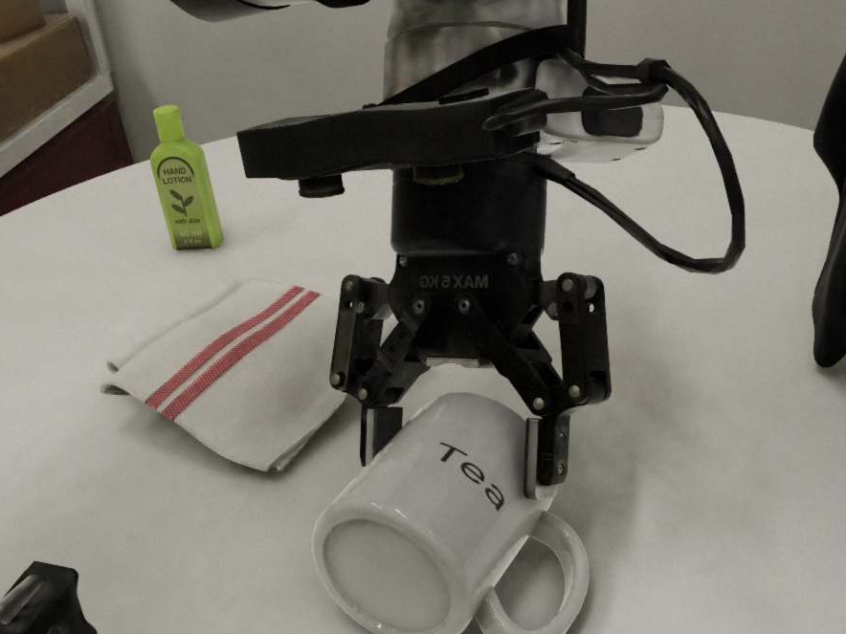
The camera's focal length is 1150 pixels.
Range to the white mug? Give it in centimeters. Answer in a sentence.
In this image, the depth of the white mug is roughly 49.0 centimeters.
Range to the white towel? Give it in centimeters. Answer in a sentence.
In this image, the depth of the white towel is roughly 70.1 centimeters.
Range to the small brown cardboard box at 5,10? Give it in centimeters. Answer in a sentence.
In this image, the depth of the small brown cardboard box at 5,10 is roughly 132.2 centimeters.
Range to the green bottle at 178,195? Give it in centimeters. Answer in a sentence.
In this image, the depth of the green bottle at 178,195 is roughly 92.2 centimeters.
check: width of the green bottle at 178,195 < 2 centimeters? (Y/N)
N
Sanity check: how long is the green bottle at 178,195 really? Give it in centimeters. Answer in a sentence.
End to end, the green bottle at 178,195 spans about 9.2 centimeters.
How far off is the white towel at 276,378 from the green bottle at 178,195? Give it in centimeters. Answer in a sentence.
The vector from the green bottle at 178,195 to the white towel at 276,378 has a length of 28.8 centimeters.
